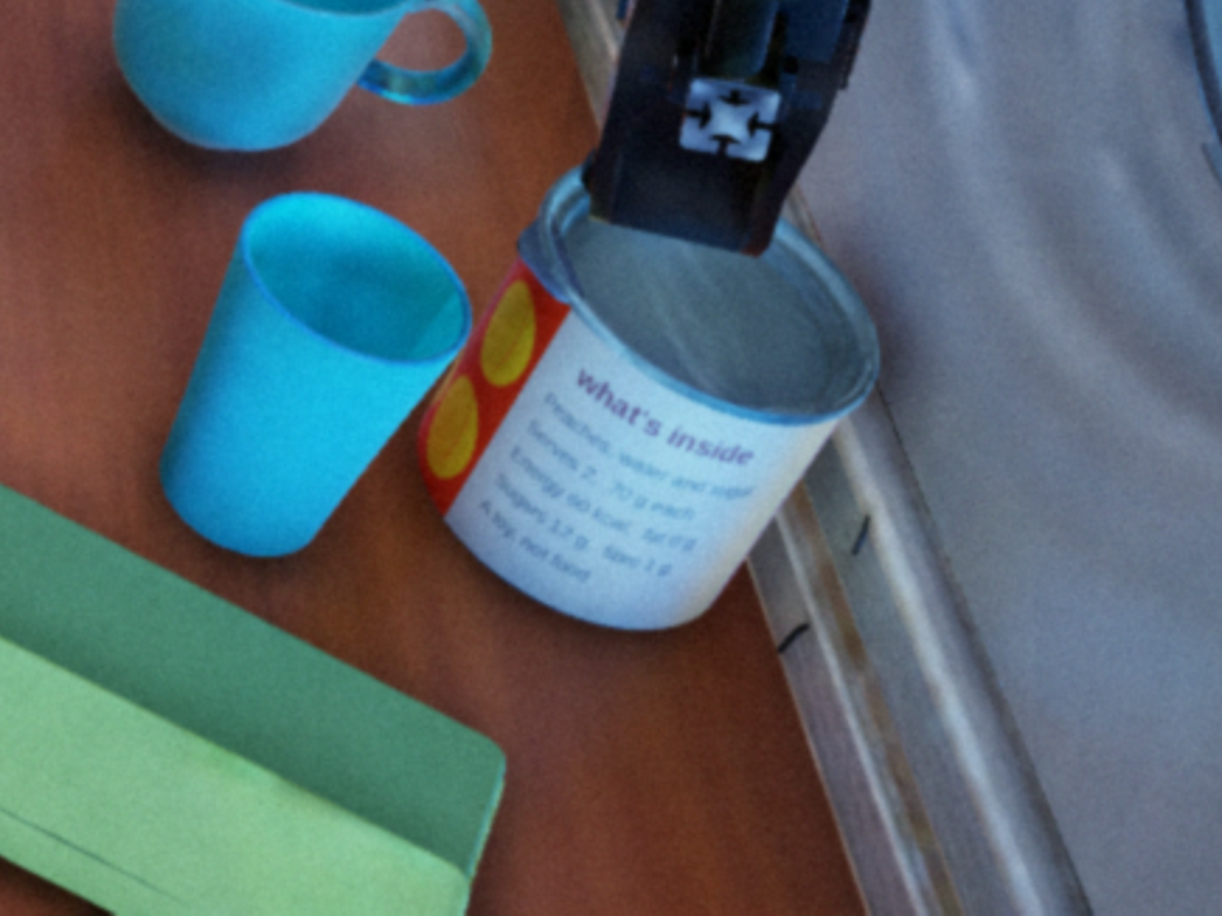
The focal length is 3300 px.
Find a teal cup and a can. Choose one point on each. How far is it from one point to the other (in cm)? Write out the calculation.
Teal cup: at (324, 372), depth: about 52.9 cm
Can: at (619, 526), depth: about 57.0 cm
Gap across the image: about 5.9 cm
Depth gap = 57.0 - 52.9 = 4.1 cm
Straight-line distance = sqrt(gap across the image^2 + depth gap^2) = sqrt(5.9^2 + 4.1^2) = 7.2 cm
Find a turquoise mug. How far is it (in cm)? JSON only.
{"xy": [271, 49], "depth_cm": 61.4}
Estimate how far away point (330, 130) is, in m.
0.669
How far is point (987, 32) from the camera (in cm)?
60.4
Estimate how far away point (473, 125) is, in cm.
69.2
